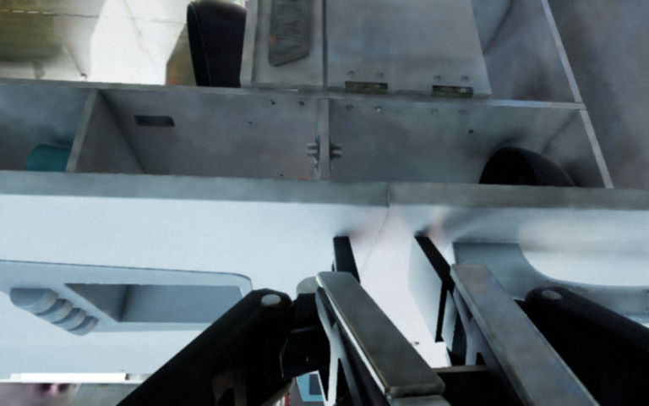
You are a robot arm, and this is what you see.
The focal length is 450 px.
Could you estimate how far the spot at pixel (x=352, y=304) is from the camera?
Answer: 10.0cm
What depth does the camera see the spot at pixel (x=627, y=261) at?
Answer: 19.4cm
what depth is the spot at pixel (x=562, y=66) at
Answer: 53.5cm
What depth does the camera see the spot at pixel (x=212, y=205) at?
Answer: 14.4cm
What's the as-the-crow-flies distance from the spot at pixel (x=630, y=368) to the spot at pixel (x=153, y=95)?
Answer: 47.7cm
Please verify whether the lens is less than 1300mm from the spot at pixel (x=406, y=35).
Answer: Yes
